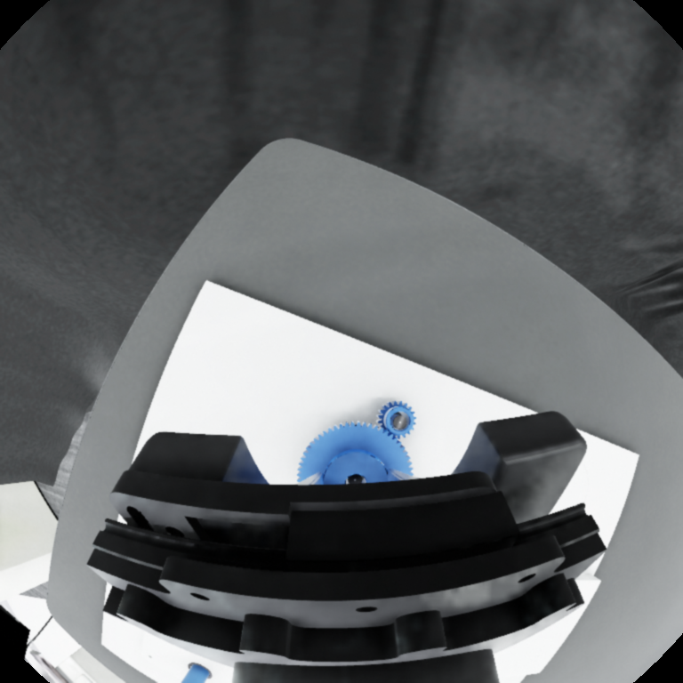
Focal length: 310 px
Seen from the camera, the surface at (286, 183) lies at a depth of 226 mm.
Seen from the camera, the small blue gear seen at (396, 432) lies at a depth of 160 mm.
Seen from the camera, the surface at (520, 405) lies at a depth of 189 mm.
